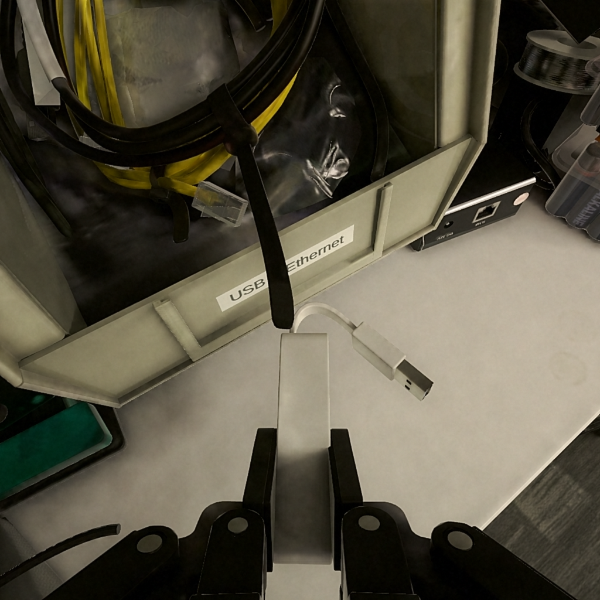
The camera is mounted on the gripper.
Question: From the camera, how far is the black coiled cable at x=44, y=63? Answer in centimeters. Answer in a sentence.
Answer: The depth of the black coiled cable at x=44, y=63 is 16.8 cm.

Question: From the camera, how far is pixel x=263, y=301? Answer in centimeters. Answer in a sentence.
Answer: The depth of pixel x=263, y=301 is 18.7 cm.

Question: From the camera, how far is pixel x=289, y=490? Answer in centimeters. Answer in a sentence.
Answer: The depth of pixel x=289, y=490 is 11.8 cm.

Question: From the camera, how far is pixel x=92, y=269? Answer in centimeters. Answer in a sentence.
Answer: The depth of pixel x=92, y=269 is 18.4 cm.

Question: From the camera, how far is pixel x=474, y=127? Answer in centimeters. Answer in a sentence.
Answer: The depth of pixel x=474, y=127 is 18.1 cm.

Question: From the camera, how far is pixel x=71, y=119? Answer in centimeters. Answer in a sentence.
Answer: The depth of pixel x=71, y=119 is 20.4 cm.

